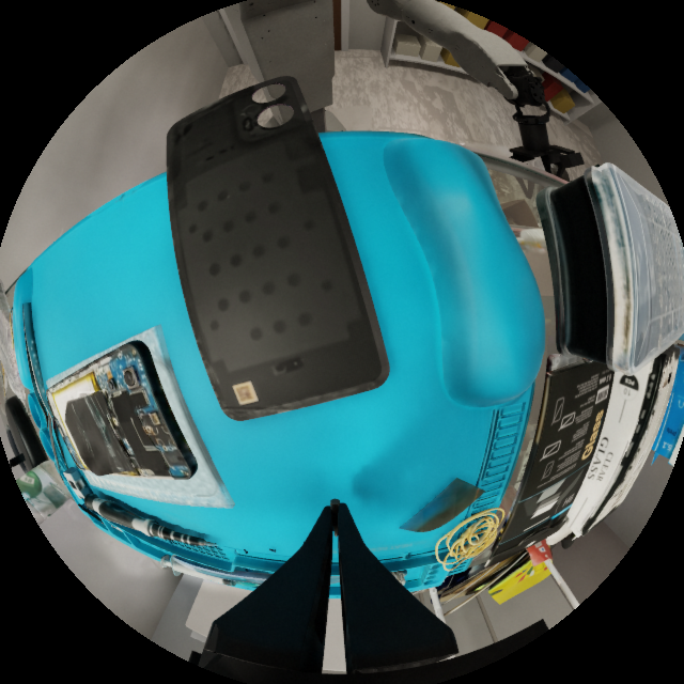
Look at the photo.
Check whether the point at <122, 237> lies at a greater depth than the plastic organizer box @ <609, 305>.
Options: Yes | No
Yes
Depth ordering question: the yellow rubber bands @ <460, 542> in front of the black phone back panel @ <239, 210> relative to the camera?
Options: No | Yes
No
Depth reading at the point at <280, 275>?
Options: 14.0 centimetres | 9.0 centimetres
9.0 centimetres
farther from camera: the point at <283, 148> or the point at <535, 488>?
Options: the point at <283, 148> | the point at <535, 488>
the point at <535, 488>
